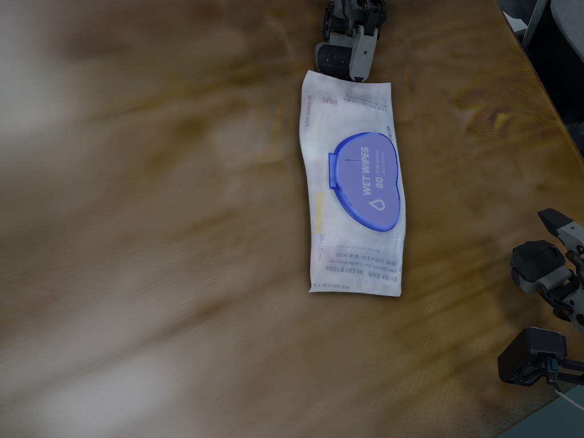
Between pixel [387, 270] and pixel [531, 23], the nearer to the camera turns out to be pixel [387, 270].
Measured in 3D, the distance from pixel [325, 114] to pixel [569, 123] is 72.8 cm.
A straight line from pixel [387, 270] to the white wet wipes pack at [367, 207] would be 6.8 cm long.
